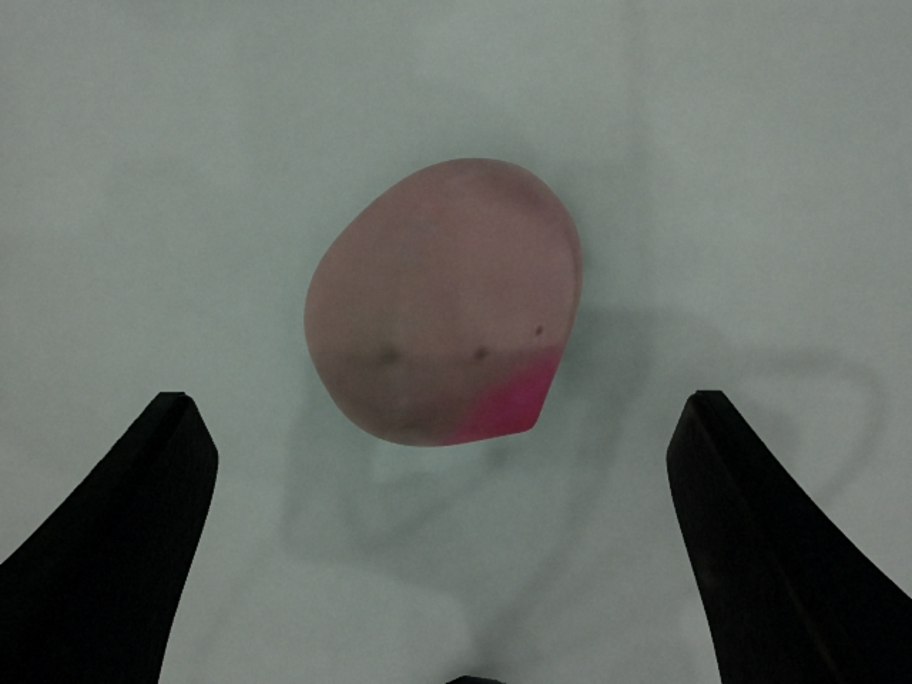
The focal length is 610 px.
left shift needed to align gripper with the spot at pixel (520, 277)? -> nope
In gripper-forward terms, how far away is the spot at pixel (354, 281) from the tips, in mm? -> Approx. 14 mm.
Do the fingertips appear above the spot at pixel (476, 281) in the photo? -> Nope.
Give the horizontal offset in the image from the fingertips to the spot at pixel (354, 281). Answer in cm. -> 1.6 cm to the left, more or less.
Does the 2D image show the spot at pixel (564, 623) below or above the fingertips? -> In the 2D image, the spot at pixel (564, 623) is below the fingertips.
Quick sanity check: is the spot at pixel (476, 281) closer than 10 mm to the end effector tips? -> nope
